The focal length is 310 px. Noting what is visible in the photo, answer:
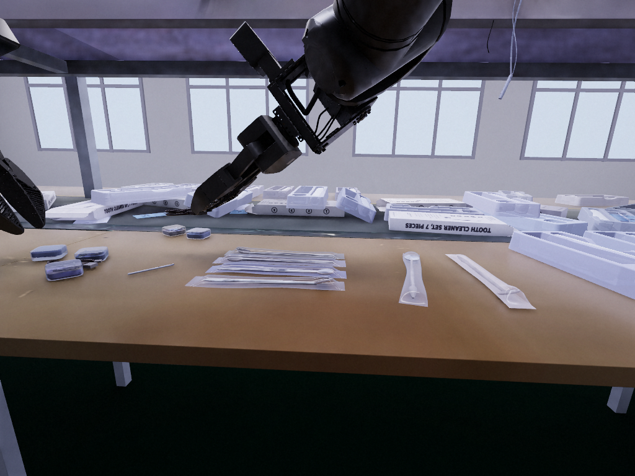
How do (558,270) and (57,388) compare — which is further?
(57,388)

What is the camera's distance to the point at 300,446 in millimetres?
1019

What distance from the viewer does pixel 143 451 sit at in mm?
992

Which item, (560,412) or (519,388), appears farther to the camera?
(519,388)

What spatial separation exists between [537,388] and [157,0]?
1.800 metres

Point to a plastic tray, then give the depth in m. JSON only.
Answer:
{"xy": [349, 204], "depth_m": 0.748}

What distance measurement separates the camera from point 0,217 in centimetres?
36.1

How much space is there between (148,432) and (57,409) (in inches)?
15.74

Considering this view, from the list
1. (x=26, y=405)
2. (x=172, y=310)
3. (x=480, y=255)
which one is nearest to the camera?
(x=172, y=310)

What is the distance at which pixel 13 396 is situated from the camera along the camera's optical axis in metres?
1.208

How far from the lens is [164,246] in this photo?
0.520 metres

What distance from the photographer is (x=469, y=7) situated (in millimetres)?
536

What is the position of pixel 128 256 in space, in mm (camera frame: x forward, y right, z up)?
(464, -288, -28)

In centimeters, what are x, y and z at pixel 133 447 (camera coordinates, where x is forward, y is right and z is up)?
(100.4, -60.6, -69.0)

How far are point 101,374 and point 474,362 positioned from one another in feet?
5.296

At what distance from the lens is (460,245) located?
560 mm

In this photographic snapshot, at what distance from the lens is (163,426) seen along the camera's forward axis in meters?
1.084

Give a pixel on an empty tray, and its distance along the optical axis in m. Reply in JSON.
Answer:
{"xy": [106, 198], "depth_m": 0.752}

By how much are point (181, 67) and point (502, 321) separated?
105.9 cm
